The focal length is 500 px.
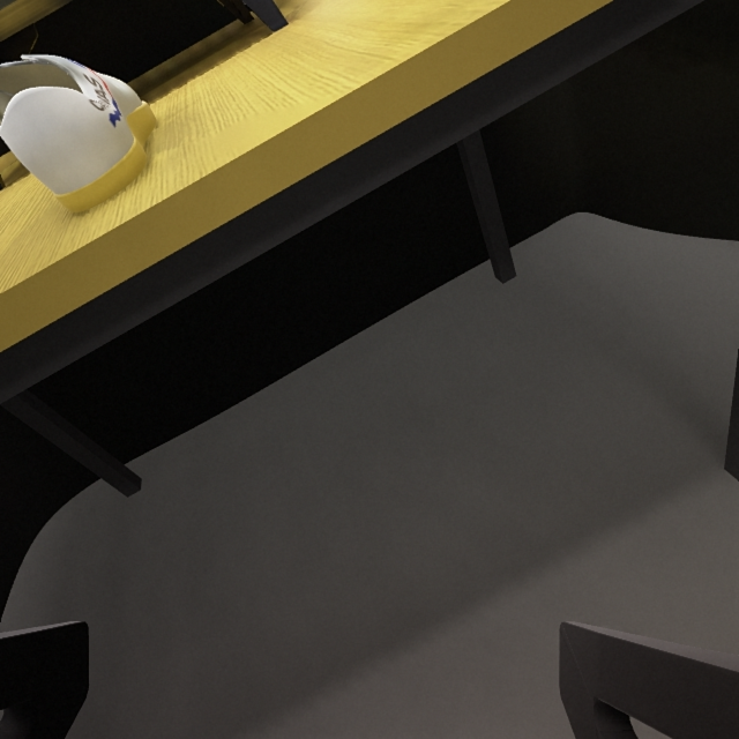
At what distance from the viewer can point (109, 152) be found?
0.294 m

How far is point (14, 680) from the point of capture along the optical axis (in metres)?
0.076

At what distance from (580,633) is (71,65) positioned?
0.425 metres

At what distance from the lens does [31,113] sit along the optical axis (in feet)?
0.865

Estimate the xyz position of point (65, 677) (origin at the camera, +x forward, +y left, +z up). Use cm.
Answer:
(8.8, 5.3, -5.4)

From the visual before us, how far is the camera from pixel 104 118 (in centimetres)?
29.2

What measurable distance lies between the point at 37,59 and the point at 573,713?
0.443 meters

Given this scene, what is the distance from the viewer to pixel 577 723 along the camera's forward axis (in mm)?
87

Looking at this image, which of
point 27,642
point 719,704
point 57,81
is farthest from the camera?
point 57,81

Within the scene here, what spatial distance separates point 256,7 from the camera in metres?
0.518

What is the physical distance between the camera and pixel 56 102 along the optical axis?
269 mm

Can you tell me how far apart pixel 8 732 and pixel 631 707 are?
9.5cm

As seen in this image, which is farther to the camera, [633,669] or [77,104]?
[77,104]

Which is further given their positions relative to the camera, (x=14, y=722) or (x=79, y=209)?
(x=79, y=209)

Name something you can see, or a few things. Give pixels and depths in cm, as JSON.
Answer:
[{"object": "white canvas shoe", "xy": [47, 110], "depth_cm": 26.7}]

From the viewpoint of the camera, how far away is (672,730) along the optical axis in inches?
2.42

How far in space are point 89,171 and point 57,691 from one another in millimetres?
286

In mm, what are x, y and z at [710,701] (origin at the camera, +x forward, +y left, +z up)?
(55, -37, -36)
